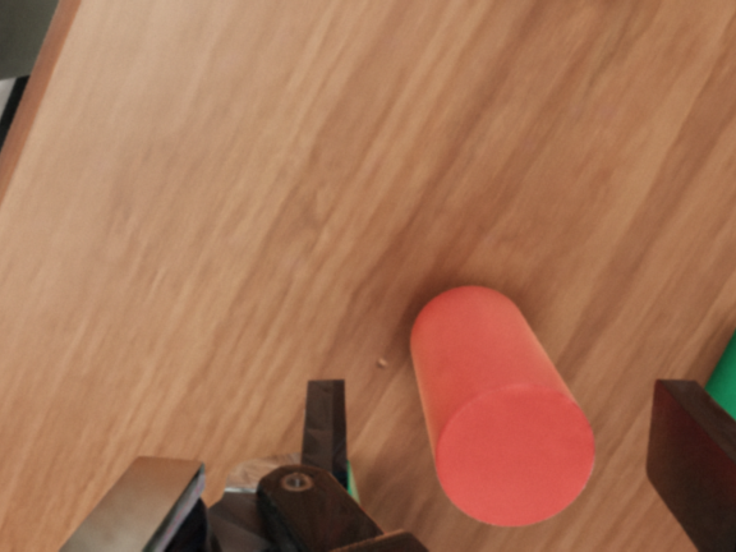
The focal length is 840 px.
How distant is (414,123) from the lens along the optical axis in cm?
20.0

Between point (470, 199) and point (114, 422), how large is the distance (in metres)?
0.110

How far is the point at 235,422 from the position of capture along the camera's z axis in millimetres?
221

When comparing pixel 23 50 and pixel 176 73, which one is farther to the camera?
pixel 23 50

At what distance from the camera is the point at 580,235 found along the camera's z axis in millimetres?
209

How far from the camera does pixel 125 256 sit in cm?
20.7

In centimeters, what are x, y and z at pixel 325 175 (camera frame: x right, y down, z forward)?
(-1.0, -2.4, 20.3)

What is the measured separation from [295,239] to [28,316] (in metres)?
0.071

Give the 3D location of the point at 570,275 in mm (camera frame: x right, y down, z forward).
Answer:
(51, 0, 212)

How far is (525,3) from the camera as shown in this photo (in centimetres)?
19.3

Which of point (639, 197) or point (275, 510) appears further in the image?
point (639, 197)

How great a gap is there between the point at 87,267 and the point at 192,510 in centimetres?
11.2

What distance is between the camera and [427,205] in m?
0.206

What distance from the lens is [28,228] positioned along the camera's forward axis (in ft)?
0.670

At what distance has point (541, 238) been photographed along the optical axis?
0.209 metres

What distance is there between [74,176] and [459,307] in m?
0.098

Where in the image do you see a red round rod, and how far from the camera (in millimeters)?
(487,422), 155 millimeters

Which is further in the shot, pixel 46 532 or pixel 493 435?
pixel 46 532
